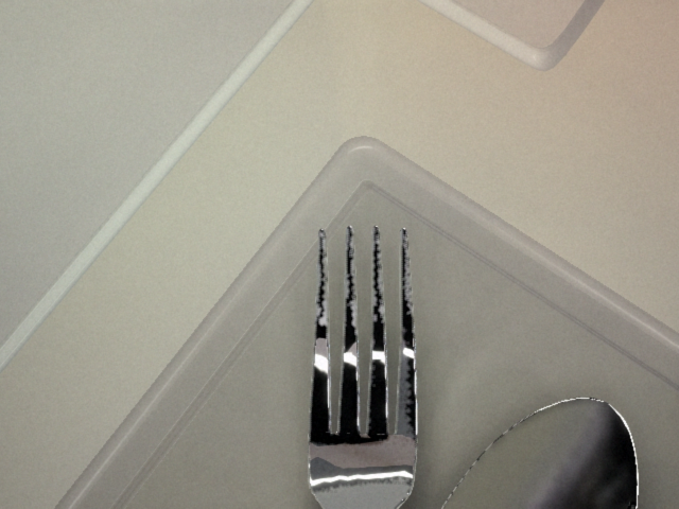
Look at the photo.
What's the depth of the spot at (350, 497) in this frame?
7.7 in.
Depth to the silver fork near (366, 469), please.
7.9 in.
Now find how far the silver fork near (366, 469) is from the spot at (616, 442).
2.2 in.
